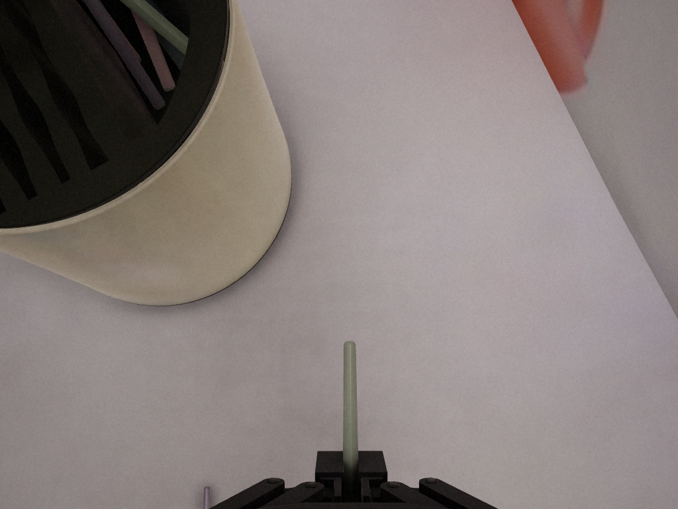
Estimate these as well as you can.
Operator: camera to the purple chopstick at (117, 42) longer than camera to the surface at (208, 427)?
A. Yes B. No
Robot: B.
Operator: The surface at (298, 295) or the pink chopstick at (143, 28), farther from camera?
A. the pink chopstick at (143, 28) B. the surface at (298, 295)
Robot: B.
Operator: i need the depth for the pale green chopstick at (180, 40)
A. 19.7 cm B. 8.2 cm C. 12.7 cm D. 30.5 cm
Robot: D.
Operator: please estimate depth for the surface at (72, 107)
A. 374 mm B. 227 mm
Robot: B.
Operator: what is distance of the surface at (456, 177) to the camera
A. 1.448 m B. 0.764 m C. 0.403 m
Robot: C.
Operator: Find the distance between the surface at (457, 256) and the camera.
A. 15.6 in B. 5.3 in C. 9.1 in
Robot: A.
